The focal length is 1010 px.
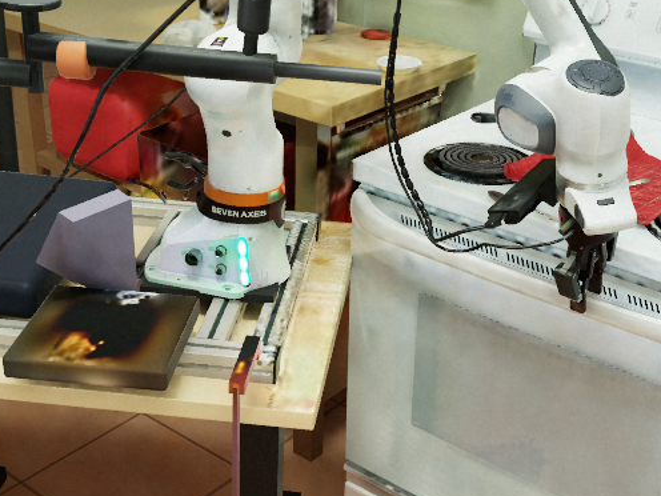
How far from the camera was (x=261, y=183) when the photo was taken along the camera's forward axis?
1.461 metres

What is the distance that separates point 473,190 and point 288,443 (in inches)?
43.34

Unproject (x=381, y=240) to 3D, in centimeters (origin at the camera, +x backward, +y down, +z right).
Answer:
(-169.5, -1.2, 8.6)

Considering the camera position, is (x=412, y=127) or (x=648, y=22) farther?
(x=412, y=127)

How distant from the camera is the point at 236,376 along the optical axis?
126.5 cm

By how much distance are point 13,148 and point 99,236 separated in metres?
0.563

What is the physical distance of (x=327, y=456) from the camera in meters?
2.416

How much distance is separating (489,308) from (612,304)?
0.706ft

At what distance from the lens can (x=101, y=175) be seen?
2.593 metres

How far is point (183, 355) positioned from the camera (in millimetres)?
1373

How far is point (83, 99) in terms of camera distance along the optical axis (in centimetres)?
249.0

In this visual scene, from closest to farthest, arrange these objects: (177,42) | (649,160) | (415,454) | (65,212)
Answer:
(65,212)
(649,160)
(415,454)
(177,42)

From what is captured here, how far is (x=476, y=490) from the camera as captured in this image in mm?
1748

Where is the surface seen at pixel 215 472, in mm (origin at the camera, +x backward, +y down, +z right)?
(-2358, 524, -269)

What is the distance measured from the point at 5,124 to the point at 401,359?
0.822 m

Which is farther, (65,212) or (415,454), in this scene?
(415,454)

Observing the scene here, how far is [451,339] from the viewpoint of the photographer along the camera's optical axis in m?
1.666

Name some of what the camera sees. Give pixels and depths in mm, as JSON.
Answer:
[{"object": "flat box", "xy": [143, 340], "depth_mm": 1330}, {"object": "grey-purple wedge-shaped block", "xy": [87, 247], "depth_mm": 1380}]
